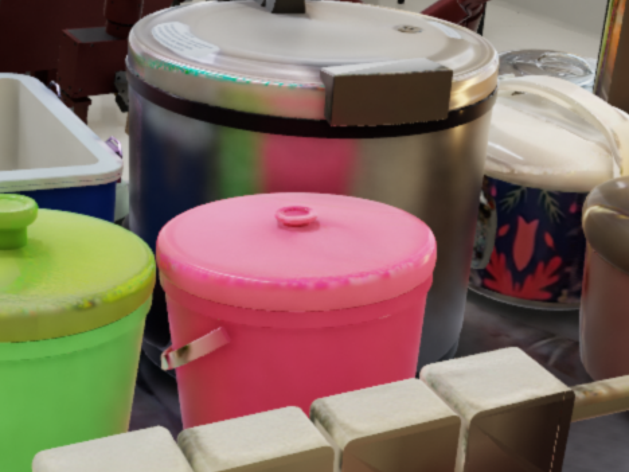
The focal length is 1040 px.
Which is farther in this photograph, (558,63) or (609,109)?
(558,63)

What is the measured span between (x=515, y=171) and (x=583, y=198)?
3.29 inches

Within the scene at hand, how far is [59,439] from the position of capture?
27.57 inches

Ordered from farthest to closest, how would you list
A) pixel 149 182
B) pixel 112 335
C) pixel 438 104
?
pixel 149 182, pixel 438 104, pixel 112 335

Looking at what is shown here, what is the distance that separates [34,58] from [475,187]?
34.03 inches

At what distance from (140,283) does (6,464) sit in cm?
15.0

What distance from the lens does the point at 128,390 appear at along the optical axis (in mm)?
751

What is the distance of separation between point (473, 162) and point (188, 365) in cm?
39.2

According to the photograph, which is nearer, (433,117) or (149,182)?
(433,117)

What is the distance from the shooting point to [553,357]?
118.3 cm

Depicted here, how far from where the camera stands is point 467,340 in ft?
3.98

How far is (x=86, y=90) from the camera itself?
129.0 centimetres

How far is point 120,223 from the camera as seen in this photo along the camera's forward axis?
55.59 inches

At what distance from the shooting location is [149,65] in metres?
0.97

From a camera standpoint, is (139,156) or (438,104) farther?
(139,156)

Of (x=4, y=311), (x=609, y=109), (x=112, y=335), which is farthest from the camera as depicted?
(x=609, y=109)

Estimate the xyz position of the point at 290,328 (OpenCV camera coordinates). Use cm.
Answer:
(-1.6, 6.3, 71.2)

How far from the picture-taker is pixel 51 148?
1057 millimetres

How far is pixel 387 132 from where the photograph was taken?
0.92 m

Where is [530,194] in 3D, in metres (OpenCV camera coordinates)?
(0.249, -0.048, 1.209)

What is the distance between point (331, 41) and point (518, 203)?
0.33 metres

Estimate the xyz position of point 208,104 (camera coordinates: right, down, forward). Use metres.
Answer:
(-0.094, -0.118, 0.927)

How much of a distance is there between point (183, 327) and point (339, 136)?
0.810ft
